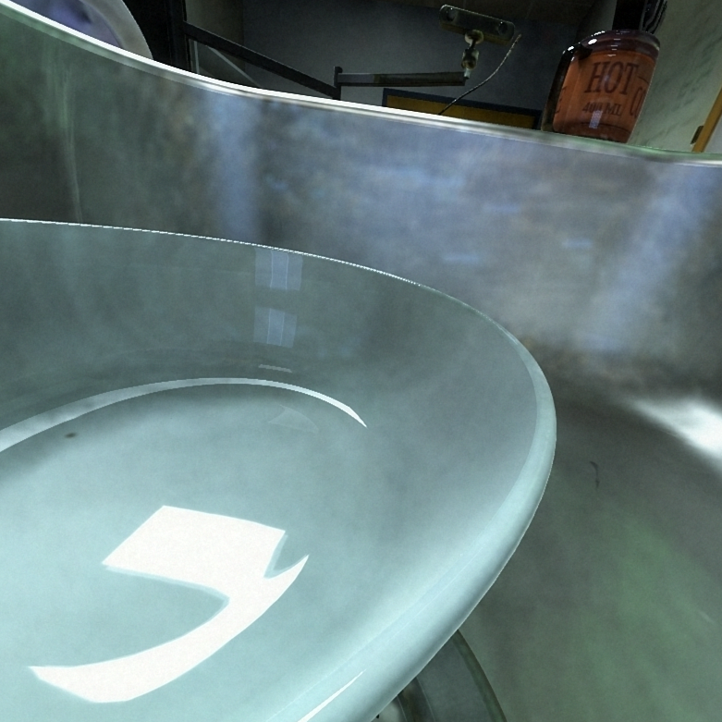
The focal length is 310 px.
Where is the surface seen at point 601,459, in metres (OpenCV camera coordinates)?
(0.120, 0.050, 0.141)

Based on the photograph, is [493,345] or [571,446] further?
[571,446]

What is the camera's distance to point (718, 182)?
15.8 cm

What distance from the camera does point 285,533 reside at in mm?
90

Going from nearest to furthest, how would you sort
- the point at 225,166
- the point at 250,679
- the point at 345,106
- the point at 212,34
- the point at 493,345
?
1. the point at 250,679
2. the point at 493,345
3. the point at 345,106
4. the point at 225,166
5. the point at 212,34

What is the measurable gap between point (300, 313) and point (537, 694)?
6.22 inches

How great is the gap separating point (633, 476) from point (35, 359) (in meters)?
0.252

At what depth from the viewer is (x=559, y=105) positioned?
366mm

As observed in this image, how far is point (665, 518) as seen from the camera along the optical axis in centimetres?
10.9

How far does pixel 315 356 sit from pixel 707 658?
6.65 inches

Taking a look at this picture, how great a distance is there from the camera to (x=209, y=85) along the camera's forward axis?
21.9 centimetres

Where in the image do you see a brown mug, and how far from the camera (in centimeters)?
(592, 71), 33.3 centimeters

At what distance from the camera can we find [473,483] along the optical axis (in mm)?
61

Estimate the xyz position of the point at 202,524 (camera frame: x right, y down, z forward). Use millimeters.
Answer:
(-43, 46, 90)

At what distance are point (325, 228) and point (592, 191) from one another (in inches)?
6.71

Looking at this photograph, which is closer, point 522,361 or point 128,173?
point 522,361

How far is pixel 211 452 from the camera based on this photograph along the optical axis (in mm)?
116

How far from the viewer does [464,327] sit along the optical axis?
10.5cm
